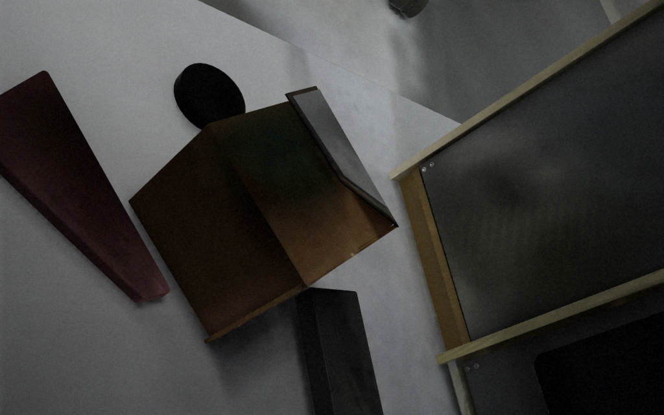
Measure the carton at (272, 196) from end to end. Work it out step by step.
Actual size ≈ 20.6 cm
Edges: (163, 260), (354, 149)
Apparent size = sqrt((354 - 163)^2 + (260 - 149)^2) = 221 px
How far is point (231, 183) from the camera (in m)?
0.514
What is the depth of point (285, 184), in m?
0.540
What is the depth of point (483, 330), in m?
0.771
